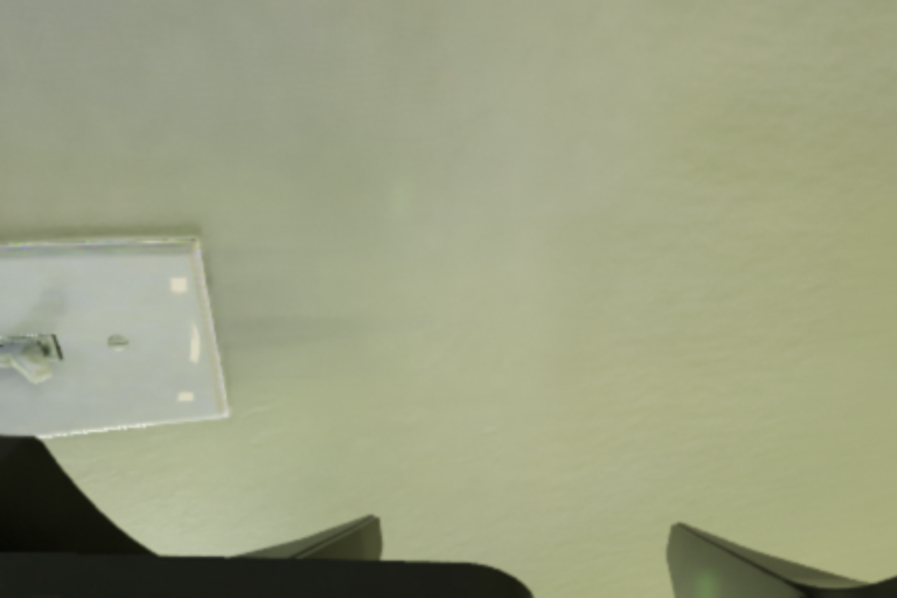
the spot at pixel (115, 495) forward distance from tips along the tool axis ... 3 in
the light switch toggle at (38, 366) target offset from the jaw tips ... Left: 6 in, up: 0 in and forward: 3 in
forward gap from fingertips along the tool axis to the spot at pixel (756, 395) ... 7 in
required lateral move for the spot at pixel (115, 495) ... Left
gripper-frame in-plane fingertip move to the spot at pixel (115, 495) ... Left: 7 in and down: 3 in
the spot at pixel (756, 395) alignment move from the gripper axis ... Right: 5 in and down: 4 in
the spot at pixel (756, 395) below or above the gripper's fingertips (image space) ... Above
